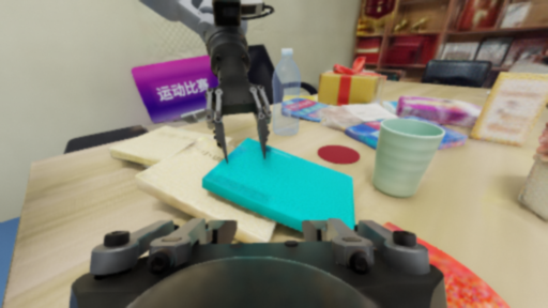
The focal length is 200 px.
i need the depth for the upright rectangular box at (515, 119)
[centimetres]
47.1 cm
Is the gold gift box at (363, 87) further back in the scene than the translucent plastic bottle at (289, 92)? Answer yes or no.
Yes
Hey, which is nearer the camera, the dark red round coaster at (336, 153) or the spot at (246, 301)?
The spot at (246, 301)
Which object lies further away from the lens, the light green cup at (393, 167) or the spot at (368, 81)?
The spot at (368, 81)
